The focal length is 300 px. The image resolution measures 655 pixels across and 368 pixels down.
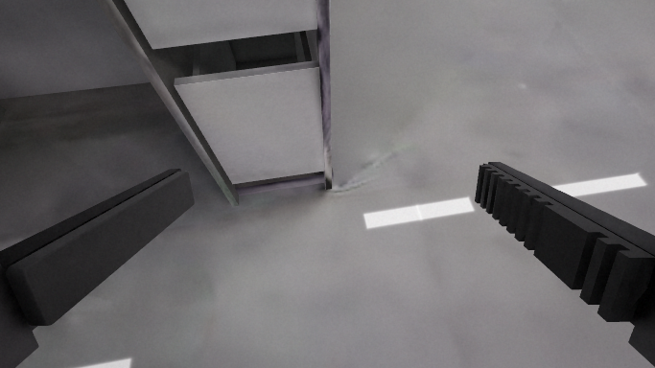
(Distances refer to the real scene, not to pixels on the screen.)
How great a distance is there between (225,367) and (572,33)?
1.383 m

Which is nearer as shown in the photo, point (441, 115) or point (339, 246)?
point (339, 246)

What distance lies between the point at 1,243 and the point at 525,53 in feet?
4.825

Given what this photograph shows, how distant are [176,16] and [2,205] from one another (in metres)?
0.742

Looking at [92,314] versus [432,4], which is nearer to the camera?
[92,314]

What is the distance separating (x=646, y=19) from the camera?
103.7 centimetres

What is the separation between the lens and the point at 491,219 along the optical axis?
2.223 feet

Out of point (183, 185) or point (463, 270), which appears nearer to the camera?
point (183, 185)

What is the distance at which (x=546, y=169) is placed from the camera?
0.742 meters

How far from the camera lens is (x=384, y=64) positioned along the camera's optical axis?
0.946 m

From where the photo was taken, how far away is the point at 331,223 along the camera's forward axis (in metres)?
0.683

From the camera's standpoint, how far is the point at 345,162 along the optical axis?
0.766 m

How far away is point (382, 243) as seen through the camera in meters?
0.656

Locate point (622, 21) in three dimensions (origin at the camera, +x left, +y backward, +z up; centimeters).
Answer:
(-101.9, -103.4, 55.9)

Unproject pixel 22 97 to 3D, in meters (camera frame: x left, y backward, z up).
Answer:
(0.872, -0.905, 0.248)

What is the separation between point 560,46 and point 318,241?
101.0 cm

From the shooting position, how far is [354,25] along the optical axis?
104.9 cm
